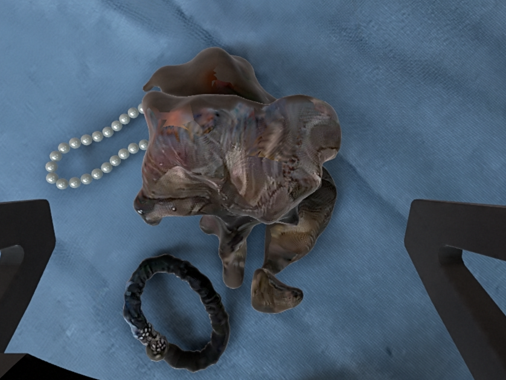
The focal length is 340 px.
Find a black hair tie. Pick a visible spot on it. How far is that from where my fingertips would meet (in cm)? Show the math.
Where the fingertips would meet: pixel (230, 221), depth ≈ 9.5 cm
Black hair tie: pixel (185, 270), depth ≈ 17.2 cm
Forward = object depth − fingertip depth = 17.2 − 9.5 = 7.7 cm
Right of the fingertips ≈ -2.1 cm
Down from the fingertips ≈ 3.7 cm
Distance = √(forward² + right² + down²) = √(7.7² + (-2.1)² + 3.7²) = 8.8 cm
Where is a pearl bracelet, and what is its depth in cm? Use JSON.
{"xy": [74, 182], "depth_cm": 17.7}
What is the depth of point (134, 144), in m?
0.184
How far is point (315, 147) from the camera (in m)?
0.123
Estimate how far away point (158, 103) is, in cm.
13.7
